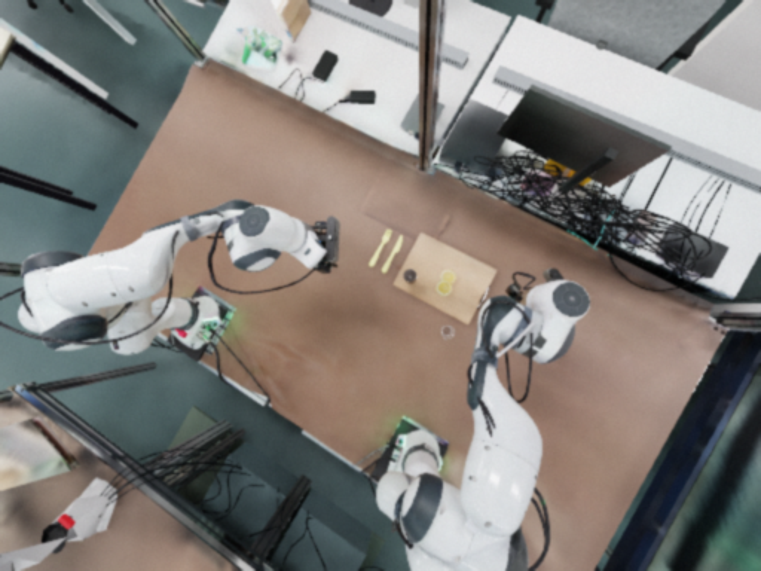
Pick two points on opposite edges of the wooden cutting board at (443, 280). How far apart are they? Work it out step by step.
Actual size ≈ 24.3 cm
Edges: (431, 306), (459, 250)
Size in the image = √((459 - 431)² + (306 - 250)²) = 63 px
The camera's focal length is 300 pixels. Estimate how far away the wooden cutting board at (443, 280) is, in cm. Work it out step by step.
Depth = focal length · actual size / size in the image = 300 · 24.3 / 63 = 115.7 cm
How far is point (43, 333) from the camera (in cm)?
60.4
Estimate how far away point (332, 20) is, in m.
1.357
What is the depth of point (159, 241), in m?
0.646
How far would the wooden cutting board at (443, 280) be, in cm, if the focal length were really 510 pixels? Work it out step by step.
Depth = focal length · actual size / size in the image = 510 · 24.3 / 63 = 196.7 cm
